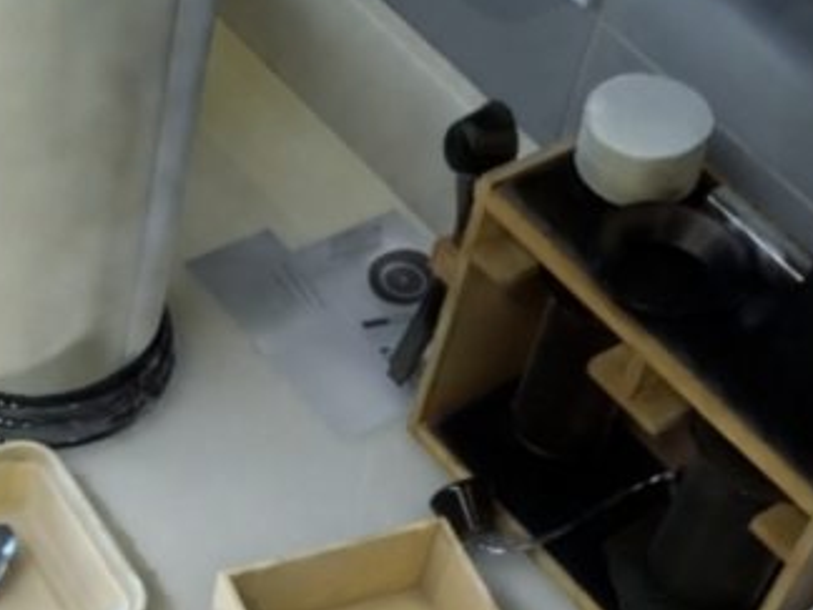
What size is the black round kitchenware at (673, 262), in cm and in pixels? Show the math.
True span ≈ 8.1 cm
Edge pixels: (592, 262), (750, 262)
Apparent span = 750 - 592 = 158 px
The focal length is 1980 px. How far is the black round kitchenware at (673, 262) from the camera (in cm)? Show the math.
Depth = focal length · true span / apparent span = 1980 · 8.1 / 158 = 101.5 cm
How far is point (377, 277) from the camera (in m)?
1.252
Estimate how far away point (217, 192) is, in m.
1.286
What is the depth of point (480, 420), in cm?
117.1
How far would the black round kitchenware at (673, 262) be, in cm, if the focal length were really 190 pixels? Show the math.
Depth = focal length · true span / apparent span = 190 · 8.1 / 158 = 9.7 cm
